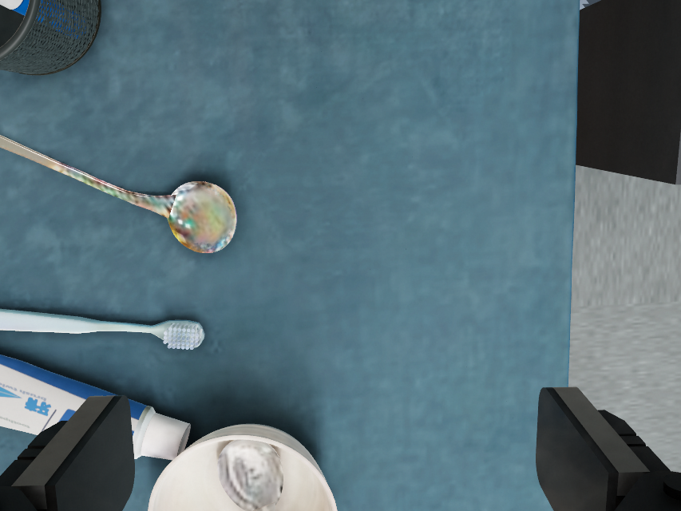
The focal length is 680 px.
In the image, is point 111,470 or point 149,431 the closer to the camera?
point 111,470

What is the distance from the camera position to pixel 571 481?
123 mm

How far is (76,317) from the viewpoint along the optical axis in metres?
0.45

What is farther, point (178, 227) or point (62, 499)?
point (178, 227)

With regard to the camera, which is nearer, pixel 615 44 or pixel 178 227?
pixel 178 227

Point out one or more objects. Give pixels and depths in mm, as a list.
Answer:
- metal spoon (199,206): 437 mm
- light blue toothbrush (18,319): 449 mm

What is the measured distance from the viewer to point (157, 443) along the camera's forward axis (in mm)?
445

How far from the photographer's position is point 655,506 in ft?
0.31

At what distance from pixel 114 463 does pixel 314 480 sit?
13.82 inches

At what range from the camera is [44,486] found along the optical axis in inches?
4.16

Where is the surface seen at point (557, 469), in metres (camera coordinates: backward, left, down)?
(-0.131, -0.042, 0.041)

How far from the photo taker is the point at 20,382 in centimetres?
44.5

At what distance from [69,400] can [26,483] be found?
1.194 ft

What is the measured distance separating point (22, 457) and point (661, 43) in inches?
18.67

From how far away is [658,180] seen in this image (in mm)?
468

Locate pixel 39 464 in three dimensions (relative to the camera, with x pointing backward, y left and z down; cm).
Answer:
(-11.2, 4.9, 3.4)

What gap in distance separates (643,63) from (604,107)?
0.245ft

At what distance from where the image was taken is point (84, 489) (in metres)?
0.12
